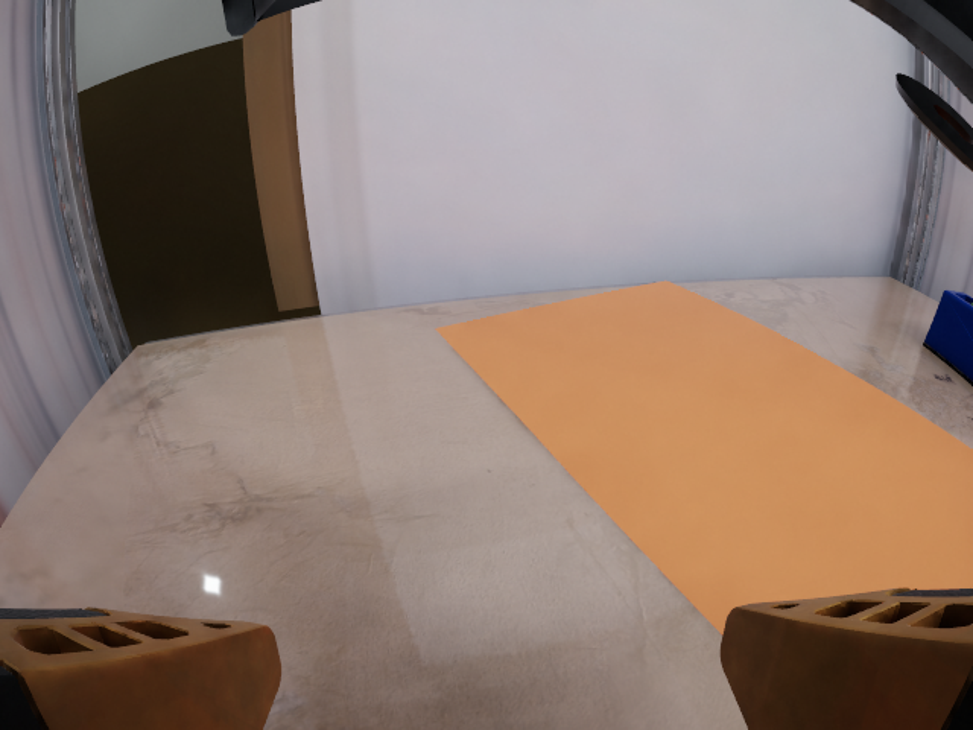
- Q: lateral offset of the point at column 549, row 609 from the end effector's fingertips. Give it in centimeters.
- right: 2.1 centimeters
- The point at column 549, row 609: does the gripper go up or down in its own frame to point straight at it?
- down
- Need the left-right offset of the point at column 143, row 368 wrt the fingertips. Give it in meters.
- left: 0.328 meters
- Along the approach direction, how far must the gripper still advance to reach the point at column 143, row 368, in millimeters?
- 272 millimeters
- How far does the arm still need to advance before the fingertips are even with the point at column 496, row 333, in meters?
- 0.303 meters
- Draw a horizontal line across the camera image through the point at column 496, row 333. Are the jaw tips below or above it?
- below
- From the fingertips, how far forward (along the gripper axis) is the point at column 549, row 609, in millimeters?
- 87 millimeters
